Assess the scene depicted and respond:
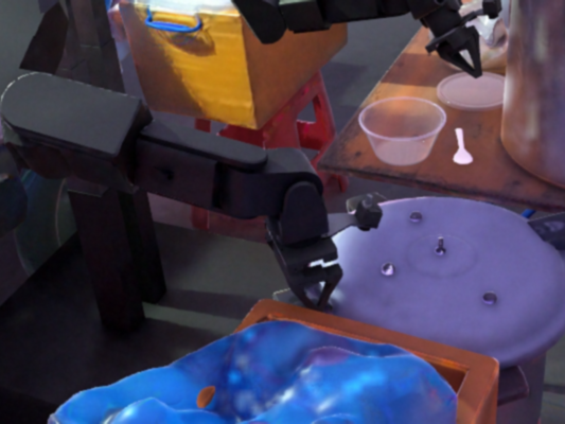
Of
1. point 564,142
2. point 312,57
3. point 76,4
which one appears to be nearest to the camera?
point 564,142

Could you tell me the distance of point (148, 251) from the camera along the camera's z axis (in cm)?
189.2

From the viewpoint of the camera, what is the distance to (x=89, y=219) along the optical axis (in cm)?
174.3

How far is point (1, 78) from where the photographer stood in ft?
3.502

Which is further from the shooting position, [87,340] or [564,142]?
[87,340]

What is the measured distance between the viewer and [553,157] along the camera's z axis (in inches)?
52.72

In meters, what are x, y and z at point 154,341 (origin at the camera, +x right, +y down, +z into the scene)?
(-0.270, 0.273, 1.861)

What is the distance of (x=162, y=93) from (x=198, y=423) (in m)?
1.467

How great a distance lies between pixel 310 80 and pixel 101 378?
104.9 cm

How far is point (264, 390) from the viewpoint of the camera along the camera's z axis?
0.916 m

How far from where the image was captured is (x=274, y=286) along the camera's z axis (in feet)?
6.492

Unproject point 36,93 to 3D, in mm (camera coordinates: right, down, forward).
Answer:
(-287, -138, 1029)

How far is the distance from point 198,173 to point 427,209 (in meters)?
0.401

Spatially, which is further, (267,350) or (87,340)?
(87,340)

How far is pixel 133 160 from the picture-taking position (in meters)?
1.033

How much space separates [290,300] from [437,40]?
618mm

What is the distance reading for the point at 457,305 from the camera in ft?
3.597
